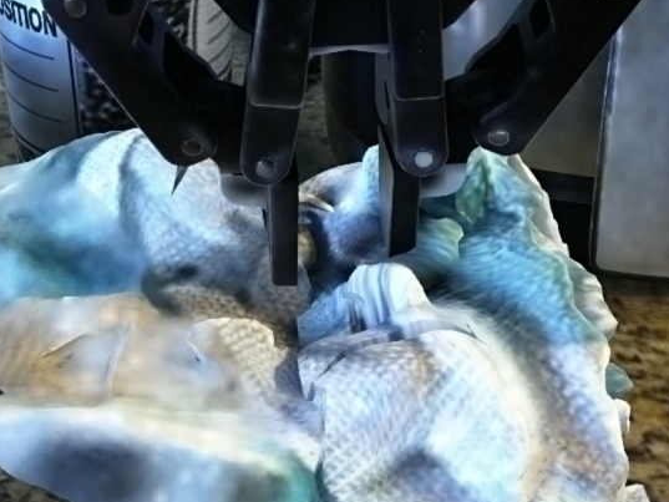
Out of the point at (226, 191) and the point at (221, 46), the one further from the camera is the point at (221, 46).
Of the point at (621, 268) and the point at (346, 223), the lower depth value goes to the point at (346, 223).
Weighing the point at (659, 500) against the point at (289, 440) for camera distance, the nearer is the point at (289, 440).
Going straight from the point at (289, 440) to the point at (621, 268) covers 16 centimetres.
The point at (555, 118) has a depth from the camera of 54 centimetres.
